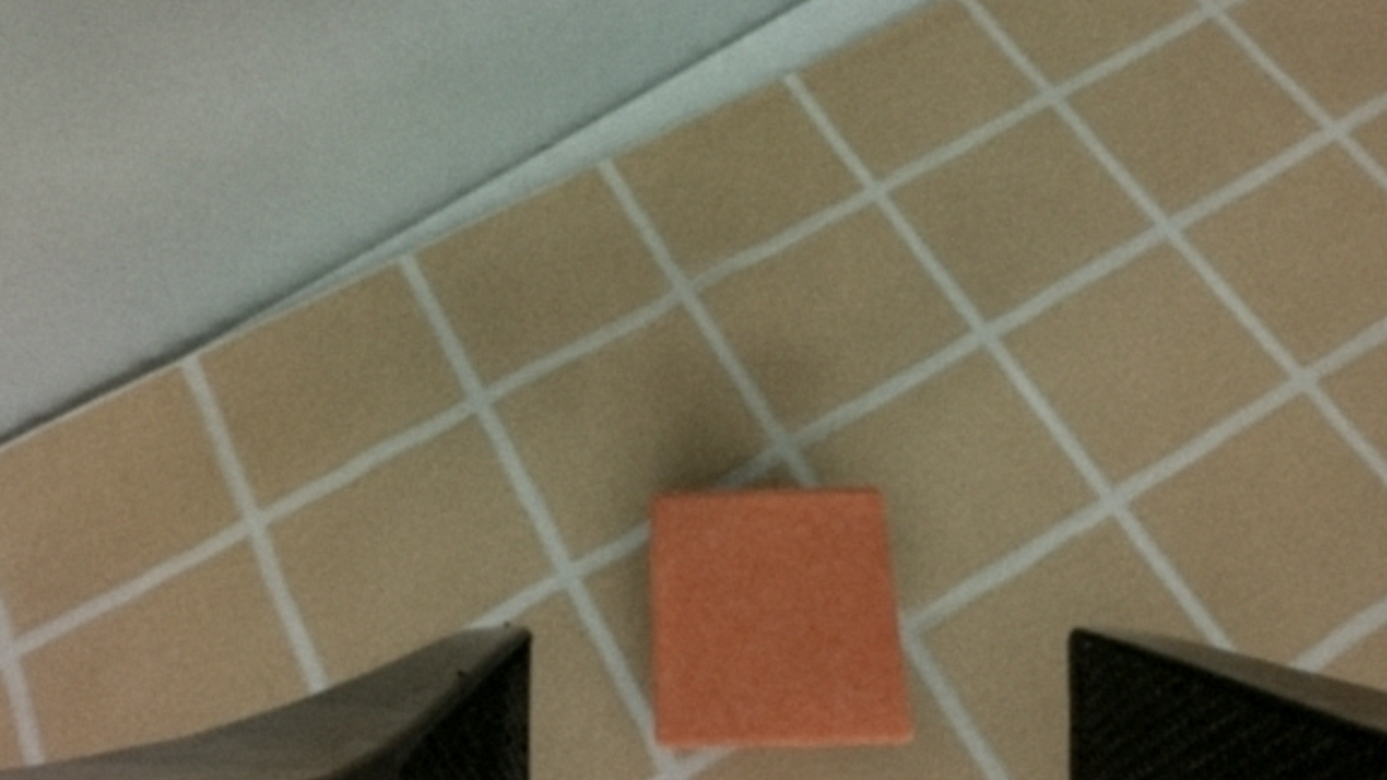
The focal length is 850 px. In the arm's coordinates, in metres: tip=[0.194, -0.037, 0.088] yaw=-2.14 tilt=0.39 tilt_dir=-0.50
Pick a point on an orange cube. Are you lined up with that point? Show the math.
Orange cube: at (740, 598)
Spot straight below the gripper: (772, 698)
Offset right in the image ≈ -0.004 m
Offset up in the image ≈ 0.013 m
Image right, in the arm's axes = (cos(yaw), sin(yaw)) = (cos(-2.14), sin(-2.14)) = (-0.539, -0.842)
Image up, in the arm's axes = (-sin(yaw), cos(yaw)) = (0.842, -0.539)
Move = offset right · image right + offset up · image up = -0.004 · (-0.539, -0.842) + 0.013 · (0.842, -0.539) = (0.013, -0.004) m
Goal = tip + move = (0.194, -0.037) + (0.013, -0.004) = (0.207, -0.041) m
Distance to move = √(0.013² + (-0.004)²) = 0.014 m
Lined up (within 0.02 m)? 0.014 < 0.02, so yes
